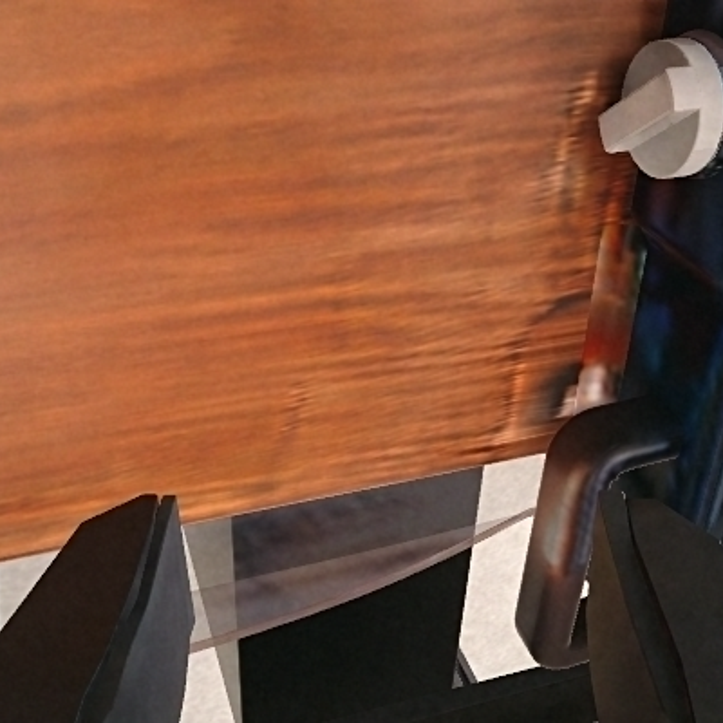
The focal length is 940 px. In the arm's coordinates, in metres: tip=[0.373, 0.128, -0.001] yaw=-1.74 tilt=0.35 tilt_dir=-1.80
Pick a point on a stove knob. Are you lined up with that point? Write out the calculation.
Stove knob: pixel (685, 116)
Spot straight below the gripper: (227, 239)
Offset right in the picture ≈ 0.088 m
Offset up in the picture ≈ 0.024 m
Picture right, in the arm's axes = (cos(yaw), sin(yaw)) = (cos(-1.74), sin(-1.74)) = (-0.168, -0.986)
Picture up, in the arm's axes = (-sin(yaw), cos(yaw)) = (0.986, -0.168)
Move = offset right * picture right + offset up * picture up = 0.088 * (-0.168, -0.986) + 0.024 * (0.986, -0.168) = (0.009, -0.091) m
New position = tip + move = (0.373, 0.128) + (0.009, -0.091) = (0.382, 0.037) m
Length of the move = sqrt(0.009^2 + (-0.091)^2) = 0.091 m
Lined up (within 0.02 m)? 0.091 >= 0.02, so no
